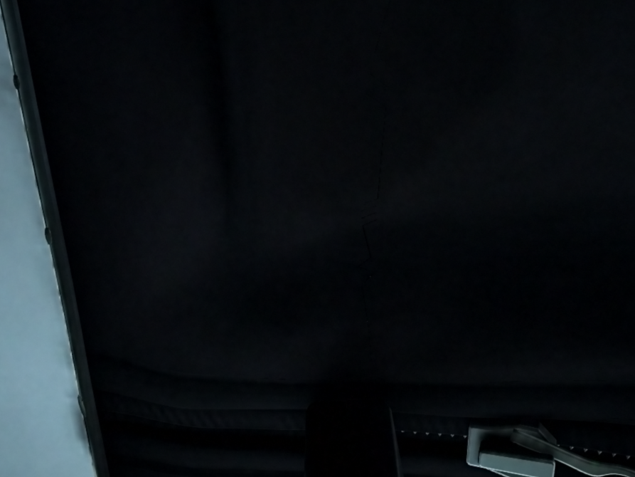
Q1. What's the depth to the point at [126, 311], in inches? Format: JSON
A1. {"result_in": 5.0}

Q2. Using depth, how far is the point at [312, 252] from the point at [126, 311], in inches? Format: JSON
A2. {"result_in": 1.2}

Q3. What's the length of the vector from the point at [42, 45] to the point at [253, 111], in inches? Format: JSON
A3. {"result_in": 1.1}

Q4. Give me the depth of the point at [276, 425]. Use inches. Format: JSON
A4. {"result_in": 5.4}

Q5. Has the point at [77, 343] got more than 9.8 inches of space between it and the camera? Format: JSON
A5. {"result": false}

